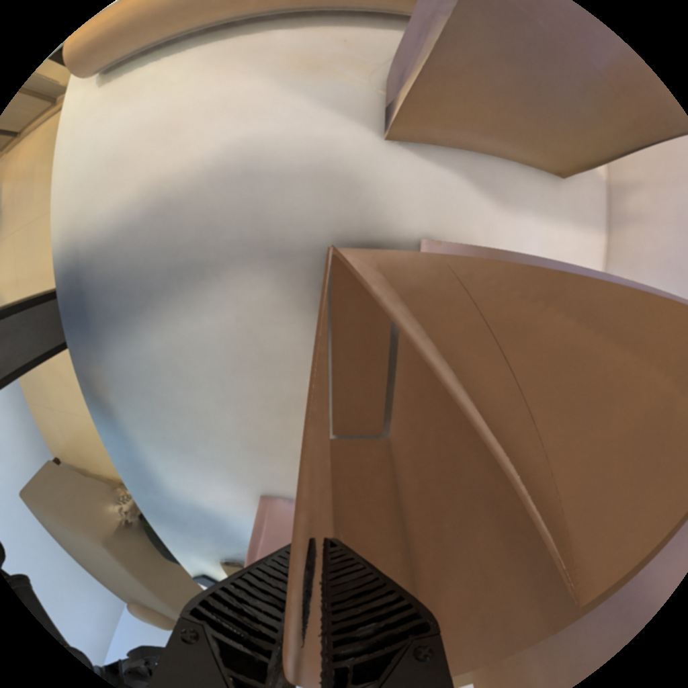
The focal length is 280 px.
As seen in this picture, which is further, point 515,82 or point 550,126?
point 550,126

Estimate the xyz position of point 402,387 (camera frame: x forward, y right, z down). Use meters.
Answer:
(0.258, 0.054, 0.040)

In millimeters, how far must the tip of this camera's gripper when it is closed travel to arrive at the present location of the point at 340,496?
160

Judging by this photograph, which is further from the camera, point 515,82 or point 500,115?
point 500,115

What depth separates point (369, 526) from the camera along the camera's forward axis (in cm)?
18.6

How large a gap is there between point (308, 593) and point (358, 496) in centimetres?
17.1

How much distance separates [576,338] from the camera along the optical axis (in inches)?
1.53

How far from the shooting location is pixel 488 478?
9.1cm

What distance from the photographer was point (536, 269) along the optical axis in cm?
6.3

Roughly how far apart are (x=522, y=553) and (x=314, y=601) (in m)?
0.081

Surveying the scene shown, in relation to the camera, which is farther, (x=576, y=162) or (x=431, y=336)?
(x=576, y=162)

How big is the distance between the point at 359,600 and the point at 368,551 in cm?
14.1

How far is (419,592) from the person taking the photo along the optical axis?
0.447ft

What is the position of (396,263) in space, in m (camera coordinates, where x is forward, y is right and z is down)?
(0.176, 0.033, -0.052)

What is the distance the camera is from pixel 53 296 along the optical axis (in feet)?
1.294

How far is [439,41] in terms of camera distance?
0.083 m

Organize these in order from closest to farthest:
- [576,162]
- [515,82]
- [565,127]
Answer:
1. [515,82]
2. [565,127]
3. [576,162]

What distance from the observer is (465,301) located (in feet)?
0.257

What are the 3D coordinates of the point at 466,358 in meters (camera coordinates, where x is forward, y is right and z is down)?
(0.061, 0.028, 0.003)

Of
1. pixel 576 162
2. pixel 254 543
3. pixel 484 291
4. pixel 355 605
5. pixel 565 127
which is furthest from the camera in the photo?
pixel 254 543

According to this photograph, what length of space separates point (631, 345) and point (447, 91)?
0.670ft

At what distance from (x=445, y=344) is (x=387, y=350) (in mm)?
213

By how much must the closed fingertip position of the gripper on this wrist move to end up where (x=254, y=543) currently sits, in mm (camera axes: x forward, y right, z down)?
(204, -106, 184)

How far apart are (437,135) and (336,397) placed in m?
0.284

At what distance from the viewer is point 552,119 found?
0.126 meters

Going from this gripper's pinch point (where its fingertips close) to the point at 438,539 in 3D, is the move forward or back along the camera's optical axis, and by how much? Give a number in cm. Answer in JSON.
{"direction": "forward", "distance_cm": 4.5}

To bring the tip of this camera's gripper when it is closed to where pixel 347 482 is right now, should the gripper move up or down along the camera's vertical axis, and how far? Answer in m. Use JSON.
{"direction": "down", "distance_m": 0.058}
